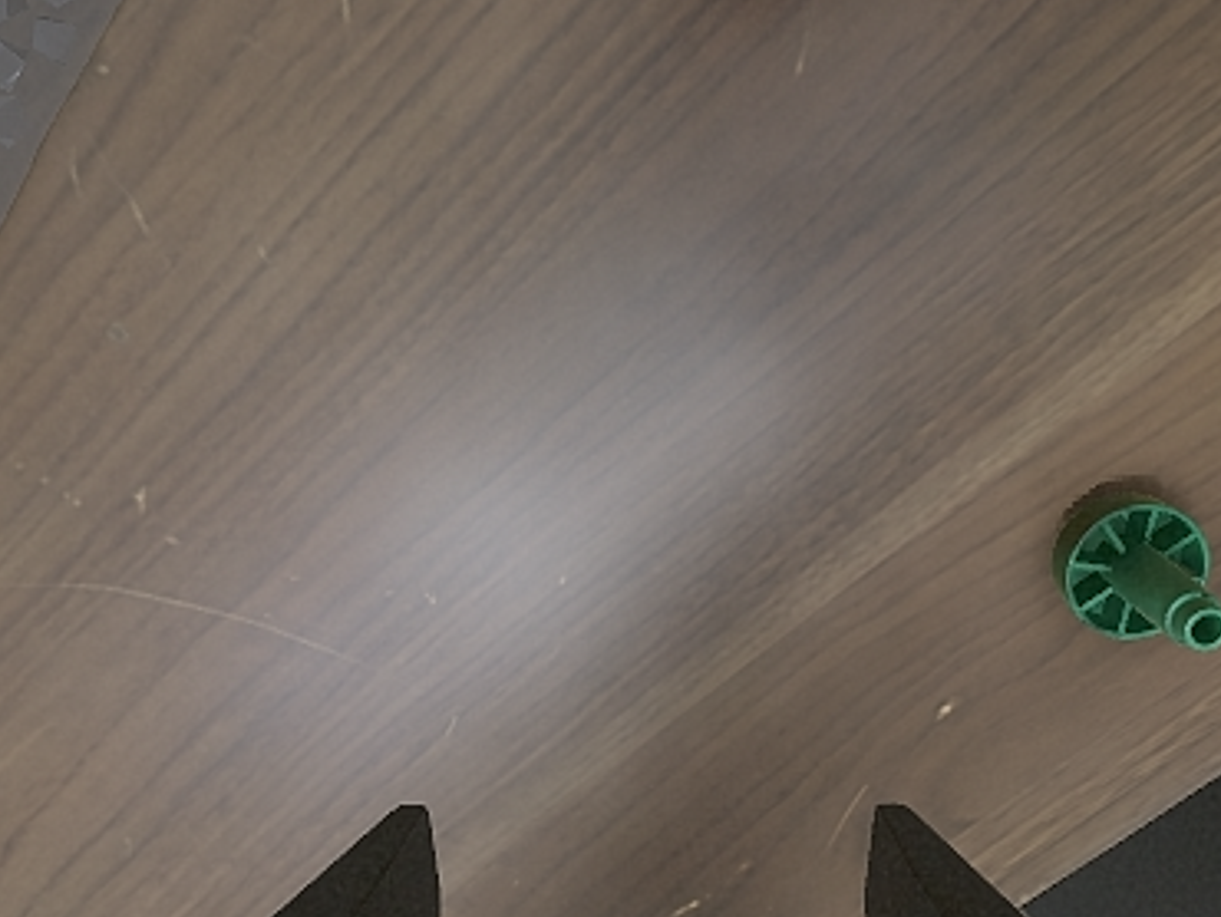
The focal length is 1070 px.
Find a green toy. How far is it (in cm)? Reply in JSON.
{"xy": [1107, 565], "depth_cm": 25.3}
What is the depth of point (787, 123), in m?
0.235
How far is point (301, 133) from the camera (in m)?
0.235
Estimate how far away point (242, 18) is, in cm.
22.8
